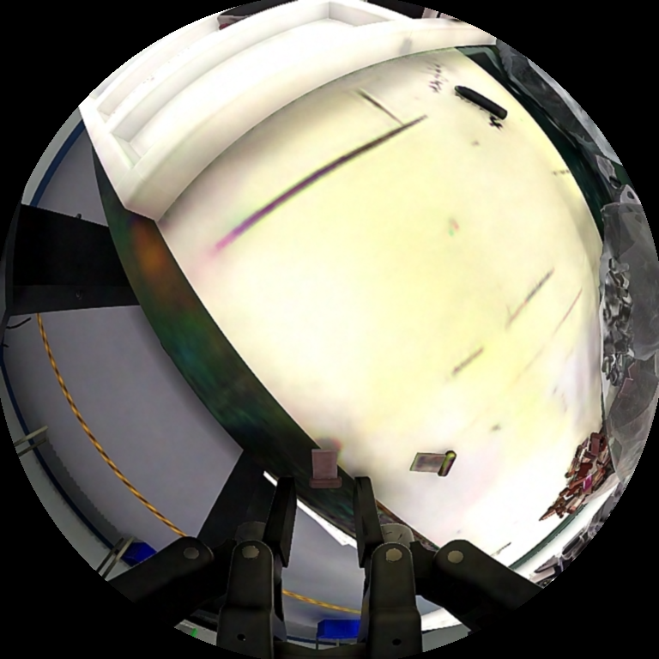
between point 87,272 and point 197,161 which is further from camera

Point 87,272

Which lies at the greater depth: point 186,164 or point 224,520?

Point 224,520

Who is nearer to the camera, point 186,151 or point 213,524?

Point 186,151

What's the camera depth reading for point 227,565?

0.04 m

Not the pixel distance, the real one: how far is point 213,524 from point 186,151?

0.76 m

